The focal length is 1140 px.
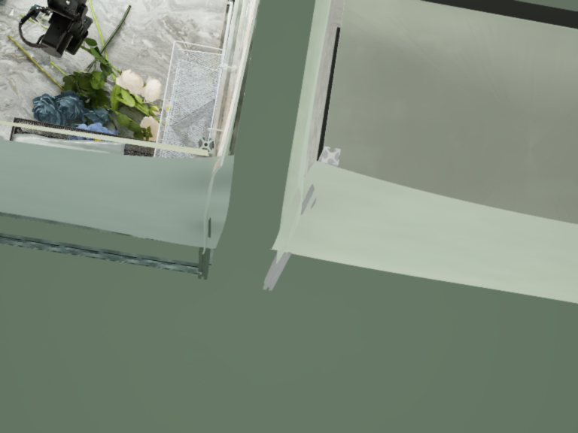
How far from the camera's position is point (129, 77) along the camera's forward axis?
9.258 feet

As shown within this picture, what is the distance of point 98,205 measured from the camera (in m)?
2.61

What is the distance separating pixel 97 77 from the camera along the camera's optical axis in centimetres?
297.9

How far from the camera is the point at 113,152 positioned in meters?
2.61

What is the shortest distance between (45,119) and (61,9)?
0.39m

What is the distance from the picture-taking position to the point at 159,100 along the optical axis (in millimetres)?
3017

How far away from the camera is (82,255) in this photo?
354.7 centimetres

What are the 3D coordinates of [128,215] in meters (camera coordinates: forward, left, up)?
(2.699, 0.379, 0.003)

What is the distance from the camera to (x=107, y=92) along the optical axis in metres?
3.01

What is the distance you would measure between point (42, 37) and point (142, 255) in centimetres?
99.2

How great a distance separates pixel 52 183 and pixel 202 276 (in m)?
1.35

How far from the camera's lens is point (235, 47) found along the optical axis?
2607 mm

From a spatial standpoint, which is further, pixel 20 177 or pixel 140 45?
pixel 140 45

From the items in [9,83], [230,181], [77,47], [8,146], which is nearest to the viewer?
[8,146]

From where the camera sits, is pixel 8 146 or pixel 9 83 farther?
pixel 9 83

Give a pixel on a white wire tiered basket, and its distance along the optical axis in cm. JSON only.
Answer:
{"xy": [216, 101], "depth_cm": 258.4}

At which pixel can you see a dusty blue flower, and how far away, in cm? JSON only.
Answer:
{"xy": [62, 112], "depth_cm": 292.7}

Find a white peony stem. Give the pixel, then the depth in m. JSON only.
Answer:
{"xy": [138, 86], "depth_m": 2.832}

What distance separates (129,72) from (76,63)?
10.08 inches

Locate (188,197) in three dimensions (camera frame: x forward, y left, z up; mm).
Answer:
(2413, 212, 41)
